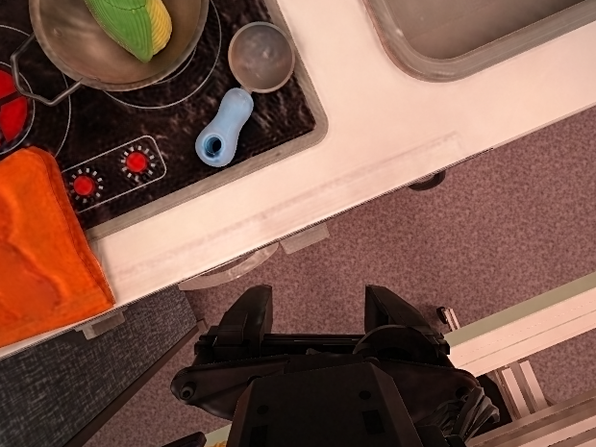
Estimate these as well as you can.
For the scoop at column 269, row 67 versus pixel column 262, row 282, closer to the camera is the scoop at column 269, row 67.
Out of pixel column 476, row 417 and pixel column 124, row 136, the one further from the camera is pixel column 124, row 136.
The extra depth of pixel column 593, row 177 over pixel column 114, row 166 is 0.61 metres.
Judging by eye, pixel column 60, row 295 is 0.21 metres from the camera.
Pixel column 593, row 177 and the scoop at column 269, row 67 are 0.99 metres apart.
The z-distance from the camera to pixel column 104, row 95 is 0.21 metres.
